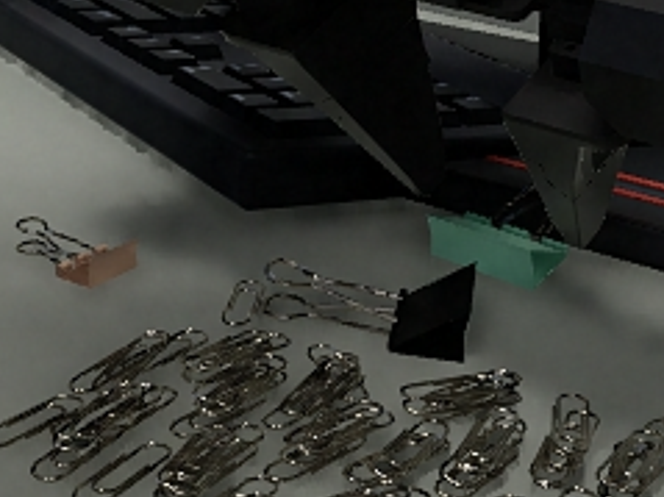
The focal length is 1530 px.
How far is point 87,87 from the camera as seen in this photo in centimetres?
52.7

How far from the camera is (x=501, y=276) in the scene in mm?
418

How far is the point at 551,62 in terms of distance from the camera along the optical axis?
1.135 ft

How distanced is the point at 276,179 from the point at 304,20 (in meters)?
0.071

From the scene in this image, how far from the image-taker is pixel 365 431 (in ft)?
1.046

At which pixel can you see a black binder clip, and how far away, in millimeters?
(445,315), 367 millimeters

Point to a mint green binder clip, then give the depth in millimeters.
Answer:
[515, 245], 408 millimeters

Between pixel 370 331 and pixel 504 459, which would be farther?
pixel 370 331

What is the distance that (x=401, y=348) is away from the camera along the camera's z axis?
36.9 centimetres

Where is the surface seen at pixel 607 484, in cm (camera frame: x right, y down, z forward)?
(5.4, 4.6, 30.4)

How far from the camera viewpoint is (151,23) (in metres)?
0.562

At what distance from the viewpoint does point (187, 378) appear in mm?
340

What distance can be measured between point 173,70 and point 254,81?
0.034m

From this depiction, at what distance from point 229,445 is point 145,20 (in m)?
0.288

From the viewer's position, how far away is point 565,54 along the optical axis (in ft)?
1.122

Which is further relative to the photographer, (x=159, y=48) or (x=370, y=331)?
(x=159, y=48)

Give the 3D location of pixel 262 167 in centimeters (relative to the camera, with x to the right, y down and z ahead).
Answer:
(-2.0, -2.3, 44.0)

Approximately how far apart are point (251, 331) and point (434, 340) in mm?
47
